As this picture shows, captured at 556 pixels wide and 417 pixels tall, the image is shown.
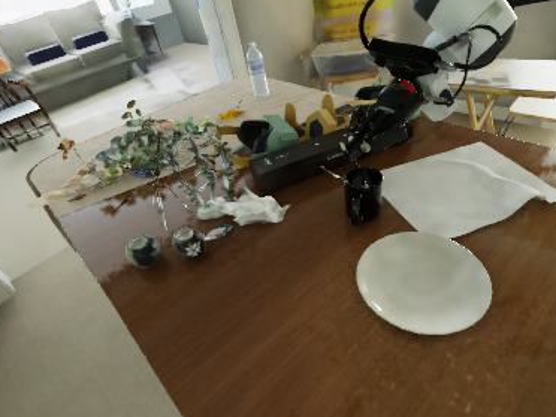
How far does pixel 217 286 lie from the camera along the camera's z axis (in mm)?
640

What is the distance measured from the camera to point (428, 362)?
452 millimetres

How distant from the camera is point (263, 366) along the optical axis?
19.51 inches

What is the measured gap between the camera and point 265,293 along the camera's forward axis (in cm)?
60.5

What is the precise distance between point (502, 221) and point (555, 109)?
60.38 inches

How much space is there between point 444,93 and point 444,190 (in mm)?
243

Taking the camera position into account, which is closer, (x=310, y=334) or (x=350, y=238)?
(x=310, y=334)

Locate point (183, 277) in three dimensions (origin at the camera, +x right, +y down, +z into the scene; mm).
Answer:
(-192, 144, 675)

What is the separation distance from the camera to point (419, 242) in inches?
23.78

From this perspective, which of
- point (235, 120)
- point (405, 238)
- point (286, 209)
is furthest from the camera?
point (235, 120)

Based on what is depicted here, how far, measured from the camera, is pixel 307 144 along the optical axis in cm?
87.8

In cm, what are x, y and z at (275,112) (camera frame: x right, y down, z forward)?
(0.0, -35.2, 123.3)

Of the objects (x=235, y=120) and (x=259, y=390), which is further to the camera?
(x=235, y=120)

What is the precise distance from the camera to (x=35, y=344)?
5.297ft

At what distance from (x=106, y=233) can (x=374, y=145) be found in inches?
26.51

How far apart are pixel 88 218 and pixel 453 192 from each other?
929mm

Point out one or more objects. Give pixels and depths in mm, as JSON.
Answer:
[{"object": "white sheet", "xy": [496, 186], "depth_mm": 705}, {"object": "water bottle", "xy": [254, 59], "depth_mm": 1274}, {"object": "white plate", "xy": [399, 277], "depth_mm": 557}]

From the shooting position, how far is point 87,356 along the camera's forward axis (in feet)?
4.935
